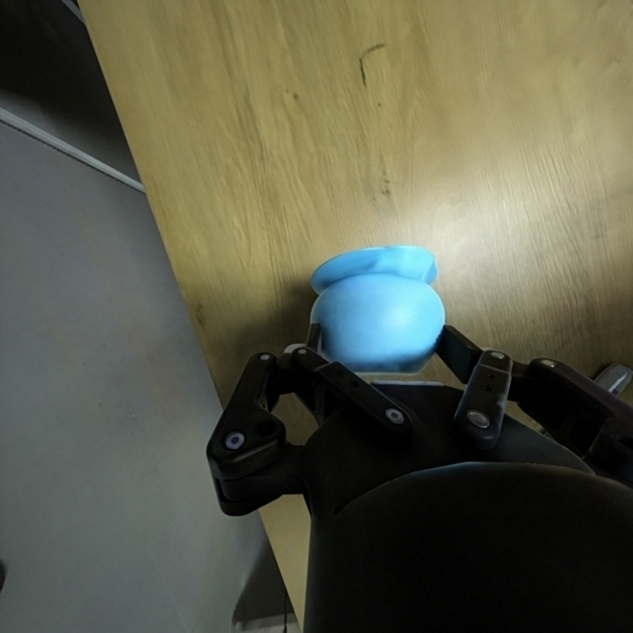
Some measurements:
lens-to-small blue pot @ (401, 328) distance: 13.1 centimetres
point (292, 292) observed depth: 25.9 centimetres
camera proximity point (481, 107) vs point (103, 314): point (481, 107)
